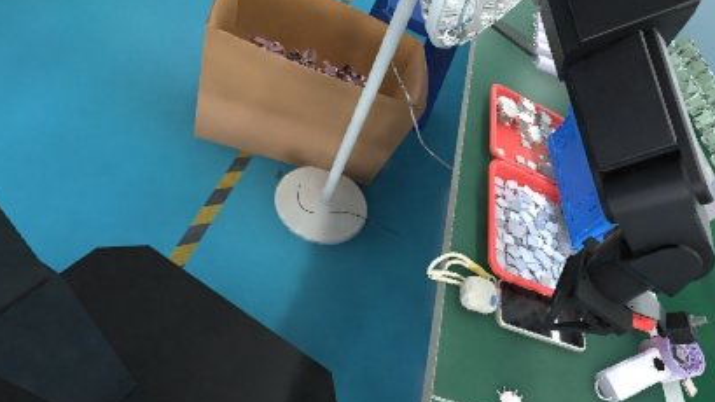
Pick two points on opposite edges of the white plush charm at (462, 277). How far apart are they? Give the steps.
Physical size ≈ 10.1 cm
Edges: (437, 257), (496, 305)
Size in pixels = √((496 - 437)² + (305 - 257)²) = 76 px
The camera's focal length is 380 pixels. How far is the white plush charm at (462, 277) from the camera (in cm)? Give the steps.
Depth = focal length × physical size / size in pixels = 380 × 10.1 / 76 = 50.5 cm
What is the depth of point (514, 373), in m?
0.49
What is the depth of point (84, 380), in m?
0.29
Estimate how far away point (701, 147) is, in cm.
124.2
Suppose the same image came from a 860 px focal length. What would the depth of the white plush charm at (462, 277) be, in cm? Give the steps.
Depth = focal length × physical size / size in pixels = 860 × 10.1 / 76 = 114.3 cm
